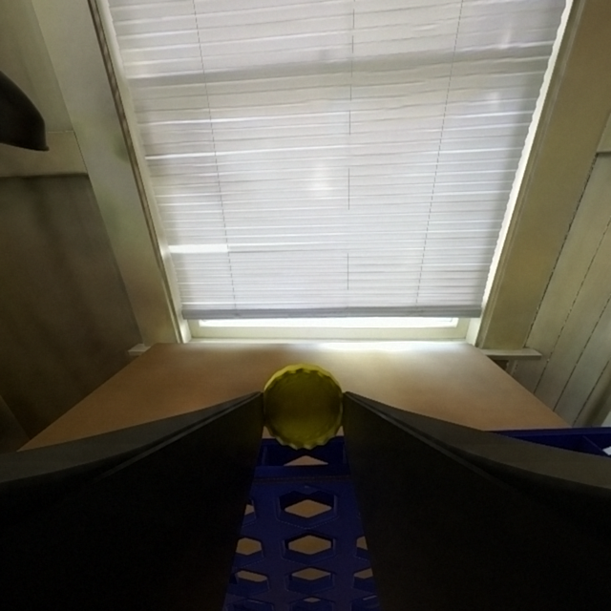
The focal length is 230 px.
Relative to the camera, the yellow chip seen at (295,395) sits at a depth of 8.5 centimetres.
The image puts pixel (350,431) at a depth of 6.9 centimetres.
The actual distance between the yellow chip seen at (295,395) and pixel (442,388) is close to 49.5 centimetres.
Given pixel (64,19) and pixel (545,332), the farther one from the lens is pixel (545,332).
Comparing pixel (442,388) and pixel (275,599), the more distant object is pixel (442,388).
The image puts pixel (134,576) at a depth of 2.4 centimetres.
